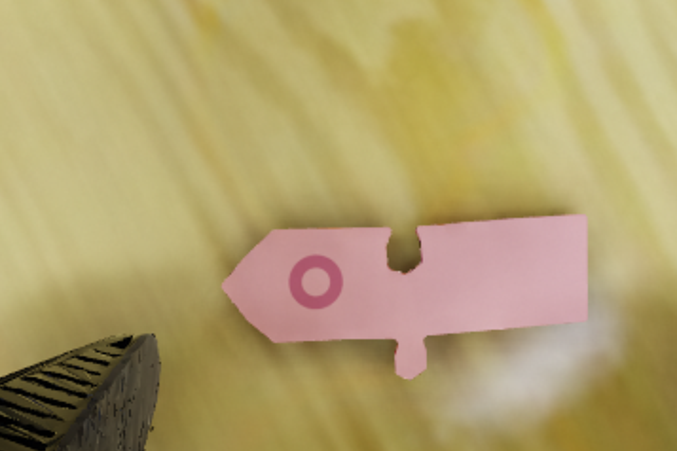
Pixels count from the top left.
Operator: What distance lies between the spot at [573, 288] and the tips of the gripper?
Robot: approximately 0.034 m
